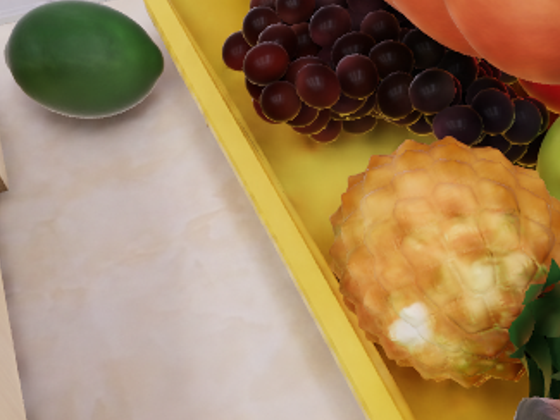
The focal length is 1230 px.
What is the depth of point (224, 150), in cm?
55.3
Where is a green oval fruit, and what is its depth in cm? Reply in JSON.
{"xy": [64, 43], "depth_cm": 62.3}
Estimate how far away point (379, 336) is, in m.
0.49
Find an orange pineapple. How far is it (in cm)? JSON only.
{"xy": [510, 255], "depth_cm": 45.6}
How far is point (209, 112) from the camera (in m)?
0.57
